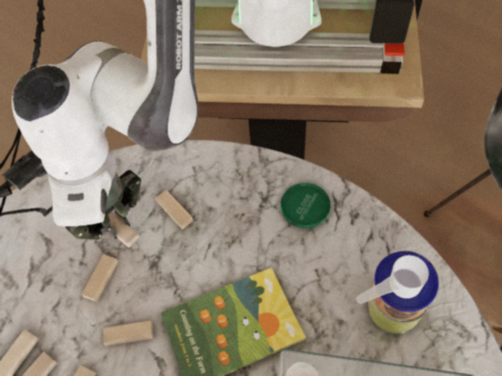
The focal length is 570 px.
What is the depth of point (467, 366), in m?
0.850
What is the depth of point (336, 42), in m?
1.175
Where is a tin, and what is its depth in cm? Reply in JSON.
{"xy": [395, 326], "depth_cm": 84.8}
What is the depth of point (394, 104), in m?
1.156
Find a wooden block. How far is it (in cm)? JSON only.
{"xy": [181, 222], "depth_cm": 97.7}
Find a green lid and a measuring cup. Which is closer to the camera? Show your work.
Green lid: at (303, 201), depth ≈ 99.7 cm
Measuring cup: at (399, 280), depth ≈ 78.9 cm
Comparison: 78.9 < 99.7
Answer: measuring cup
